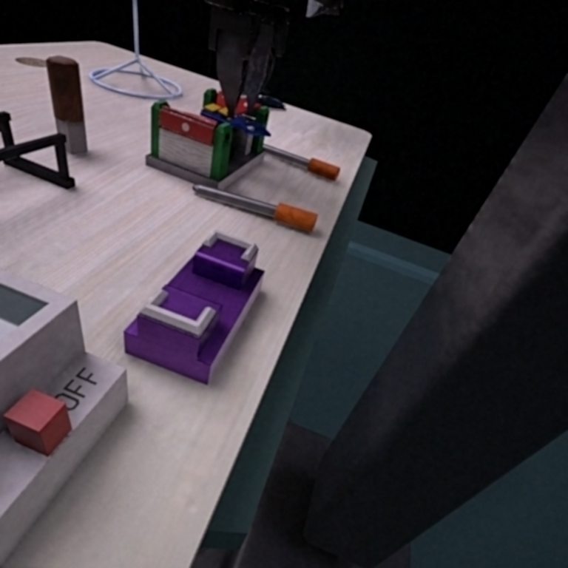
Looking at the purple block @ 197,338, how wide is it? Measure in centimeters.
Around 5.2 centimeters across.
Quick question, how long is the purple block @ 197,338? Measure in centimeters.
Best guess, 9.6 centimeters.
Please report the distance between the lens and the rack @ 13,161. Measure in centimeters.
Its depth is about 31.1 centimeters.
